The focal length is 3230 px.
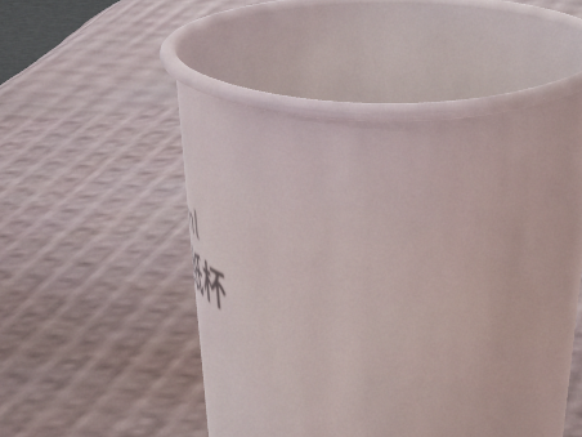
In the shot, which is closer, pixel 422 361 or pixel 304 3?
pixel 422 361

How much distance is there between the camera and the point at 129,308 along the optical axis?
664 mm

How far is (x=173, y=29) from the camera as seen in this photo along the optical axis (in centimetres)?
89.5

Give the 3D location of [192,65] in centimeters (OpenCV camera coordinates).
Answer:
(-1.6, -2.5, 53.5)

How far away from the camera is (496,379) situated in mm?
512

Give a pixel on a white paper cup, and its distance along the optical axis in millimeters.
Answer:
(358, 303), 502 millimeters

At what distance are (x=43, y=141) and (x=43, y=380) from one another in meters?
0.169

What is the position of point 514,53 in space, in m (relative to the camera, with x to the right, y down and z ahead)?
(0.038, -0.028, 0.552)

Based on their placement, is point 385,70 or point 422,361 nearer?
point 422,361

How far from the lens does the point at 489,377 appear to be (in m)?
0.511

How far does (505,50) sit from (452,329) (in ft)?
0.220

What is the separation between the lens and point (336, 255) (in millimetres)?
500

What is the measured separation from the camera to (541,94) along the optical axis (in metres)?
0.497

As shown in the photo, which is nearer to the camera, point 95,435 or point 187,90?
point 187,90

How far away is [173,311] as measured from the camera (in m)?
0.663

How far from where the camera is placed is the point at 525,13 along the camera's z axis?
549mm

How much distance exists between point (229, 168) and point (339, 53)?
59mm
